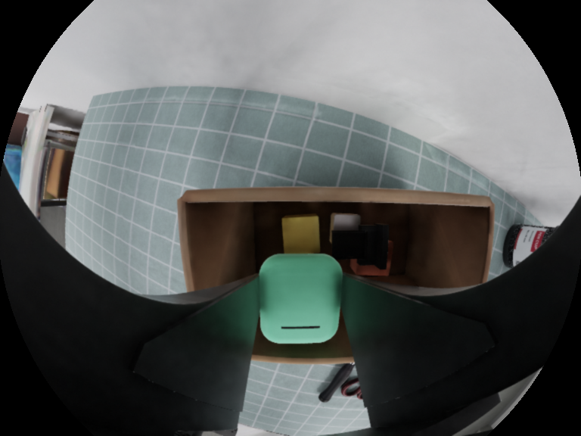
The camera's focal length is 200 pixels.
In the real scene, the black handled screwdriver at (325,396) and the mint earphone case at (301,293) are separated by 274 millimetres, point to point.
The spot at pixel (304,248) sits 189 millimetres from the camera.
Seen from the camera, the white block at (339,221) lies at a depth of 185 millimetres.
The distance from the camera to the mint earphone case at (301,293) is 94 millimetres.
Of the black handled screwdriver at (325,396) and the yellow block at (301,236), the camera is farther from the black handled screwdriver.
The camera's distance to the spot at pixel (291,288) comes out to 94 millimetres.
The spot at pixel (307,272) sits 94 millimetres from the camera.
